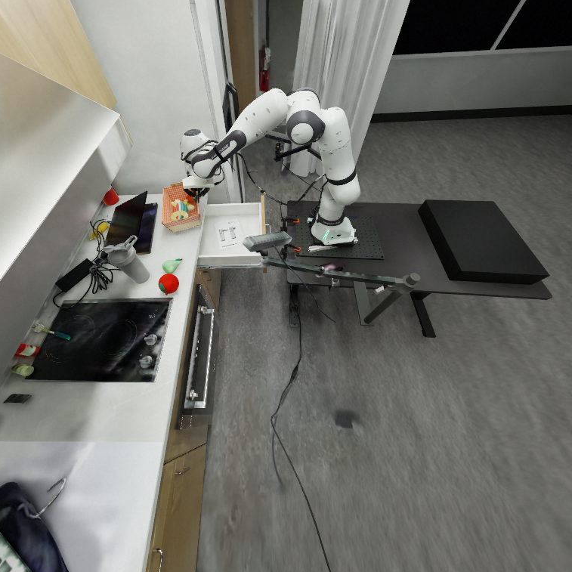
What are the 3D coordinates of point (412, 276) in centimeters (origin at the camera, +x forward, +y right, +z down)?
(75.1, 35.5, -4.5)

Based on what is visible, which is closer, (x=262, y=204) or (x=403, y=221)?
(x=262, y=204)

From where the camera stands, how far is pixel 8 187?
268mm

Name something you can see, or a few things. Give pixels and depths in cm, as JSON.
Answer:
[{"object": "black electronic equipment", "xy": [79, 270], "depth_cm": 89.0}, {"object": "light grey panel", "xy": [217, 78], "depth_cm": 78.8}, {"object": "oven door", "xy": [209, 347], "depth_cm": 112.9}, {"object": "dark blue fabric", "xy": [3, 499], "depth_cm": 56.2}, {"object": "cabinet door", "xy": [190, 489], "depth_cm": 107.3}]

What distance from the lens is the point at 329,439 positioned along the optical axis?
5.175 feet

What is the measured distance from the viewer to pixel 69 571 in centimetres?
59.2

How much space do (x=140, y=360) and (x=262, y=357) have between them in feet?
3.351

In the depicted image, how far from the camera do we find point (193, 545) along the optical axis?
114.0 centimetres

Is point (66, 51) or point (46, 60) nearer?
point (46, 60)

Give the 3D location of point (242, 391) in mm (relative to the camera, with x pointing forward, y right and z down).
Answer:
(1613, -336, 669)

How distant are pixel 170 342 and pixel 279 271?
4.293 ft

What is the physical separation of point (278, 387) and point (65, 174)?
1608 millimetres

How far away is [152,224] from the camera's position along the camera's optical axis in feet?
3.457

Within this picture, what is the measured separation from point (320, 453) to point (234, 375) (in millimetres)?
658

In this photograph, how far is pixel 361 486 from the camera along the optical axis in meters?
1.509

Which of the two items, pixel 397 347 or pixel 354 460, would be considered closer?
pixel 354 460

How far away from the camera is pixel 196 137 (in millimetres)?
757

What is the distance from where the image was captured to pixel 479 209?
1377 mm
